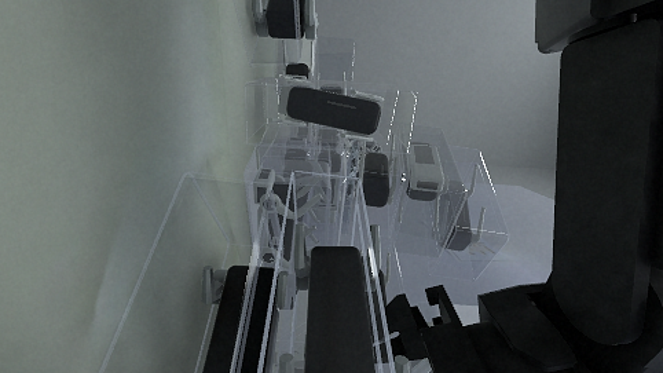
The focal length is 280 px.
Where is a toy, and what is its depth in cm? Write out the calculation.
Location: (285, 116)
Opposite edges: (244, 108), (413, 118)
Apparent size = sqrt((413 - 244)^2 + (118 - 108)^2) = 169 px
Actual size ≈ 15.7 cm
Depth = focal length * actual size / apparent size = 280 * 15.7 / 169 = 26.0 cm
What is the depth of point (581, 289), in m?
0.149
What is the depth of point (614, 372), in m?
0.146
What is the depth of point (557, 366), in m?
0.156
